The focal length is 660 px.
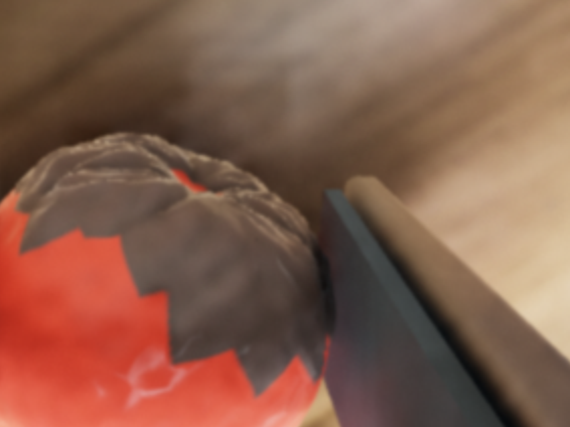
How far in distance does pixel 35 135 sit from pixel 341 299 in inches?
1.86

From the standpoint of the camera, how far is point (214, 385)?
5.5 cm

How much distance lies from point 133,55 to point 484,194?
0.054 m

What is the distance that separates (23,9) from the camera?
81 mm

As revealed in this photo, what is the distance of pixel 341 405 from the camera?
0.228ft

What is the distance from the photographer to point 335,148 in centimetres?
9.4

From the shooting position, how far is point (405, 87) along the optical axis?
92 mm

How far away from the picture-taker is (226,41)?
8.6 centimetres

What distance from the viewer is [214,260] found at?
0.055 meters

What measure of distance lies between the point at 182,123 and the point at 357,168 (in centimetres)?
2.6

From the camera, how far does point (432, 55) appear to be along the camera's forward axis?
0.300ft

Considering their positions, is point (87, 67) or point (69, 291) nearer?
point (69, 291)

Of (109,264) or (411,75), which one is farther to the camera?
(411,75)

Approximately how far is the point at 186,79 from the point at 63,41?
0.66 inches

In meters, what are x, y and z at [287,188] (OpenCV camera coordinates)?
(0.000, -0.004, 0.095)

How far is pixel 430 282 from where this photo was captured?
0.055 m

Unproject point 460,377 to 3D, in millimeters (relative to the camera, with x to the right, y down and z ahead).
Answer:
(11, 11, 45)

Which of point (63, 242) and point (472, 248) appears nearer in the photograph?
point (63, 242)

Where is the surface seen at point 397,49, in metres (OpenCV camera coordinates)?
(0.015, -0.022, 0.090)
